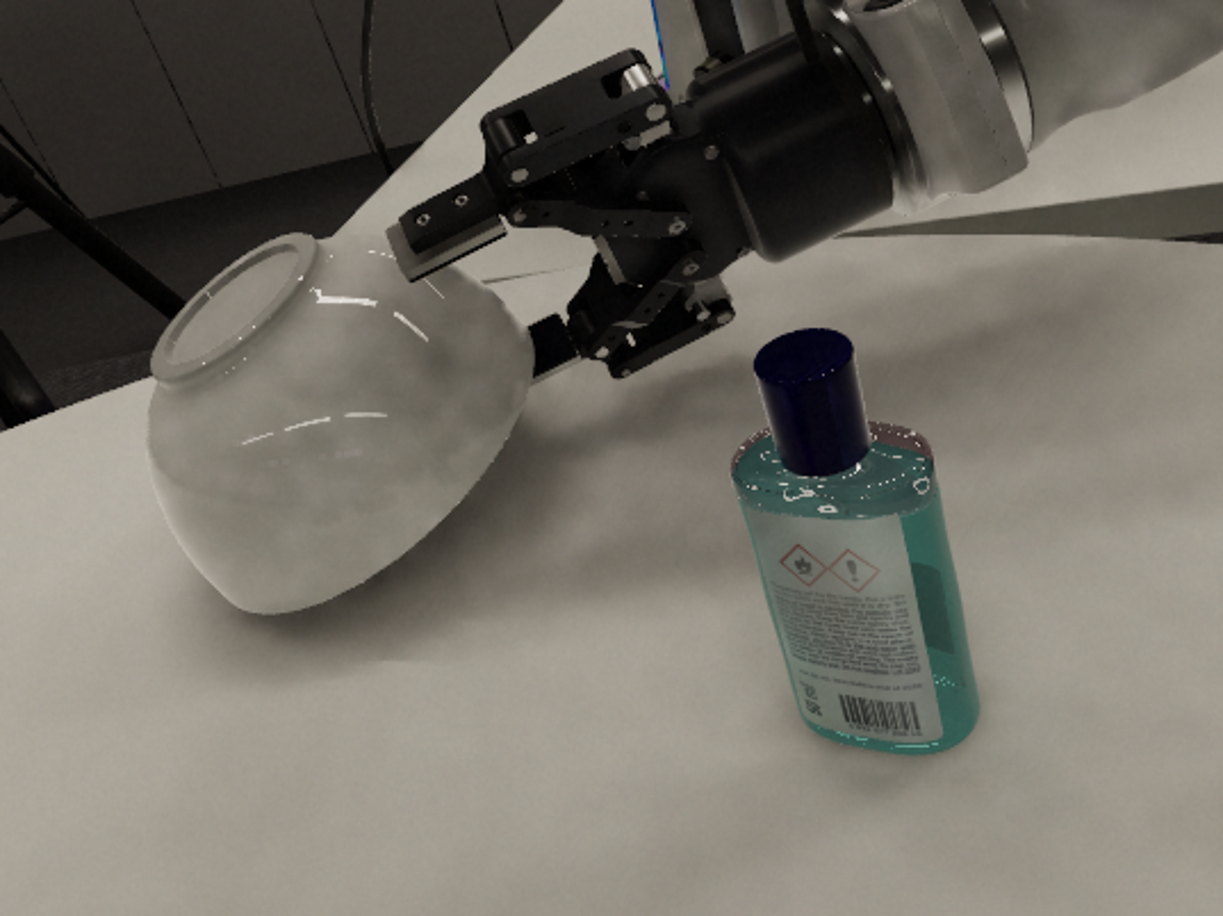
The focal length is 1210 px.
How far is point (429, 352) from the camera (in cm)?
41.4
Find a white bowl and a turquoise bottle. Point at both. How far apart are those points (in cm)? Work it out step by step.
White bowl: at (272, 468), depth ≈ 39.6 cm
Turquoise bottle: at (905, 655), depth ≈ 29.2 cm
Gap in the image plane ≈ 18.9 cm
Depth gap = 39.6 - 29.2 = 10.4 cm
Total distance = sqrt(gap in the image plane^2 + depth gap^2) = sqrt(18.9^2 + 10.4^2) = 21.6 cm
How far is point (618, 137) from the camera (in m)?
0.387
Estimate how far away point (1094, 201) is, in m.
0.551
